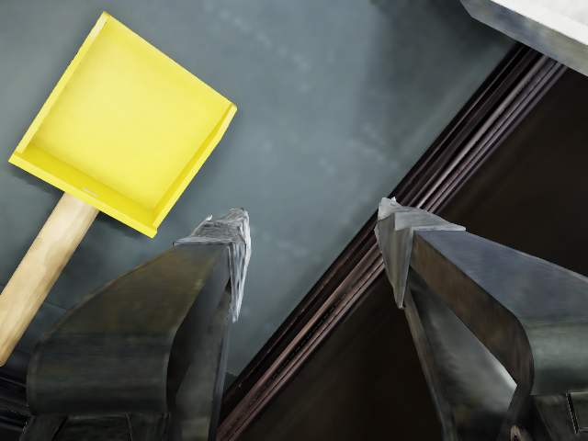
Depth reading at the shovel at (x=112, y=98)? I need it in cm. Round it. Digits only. 24
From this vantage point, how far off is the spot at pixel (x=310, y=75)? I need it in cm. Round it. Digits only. 25
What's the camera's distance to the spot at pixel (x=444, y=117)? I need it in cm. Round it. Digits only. 28
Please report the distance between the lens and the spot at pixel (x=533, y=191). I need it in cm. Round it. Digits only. 25
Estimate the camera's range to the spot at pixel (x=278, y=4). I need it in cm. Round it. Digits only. 24
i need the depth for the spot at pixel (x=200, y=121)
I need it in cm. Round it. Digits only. 25
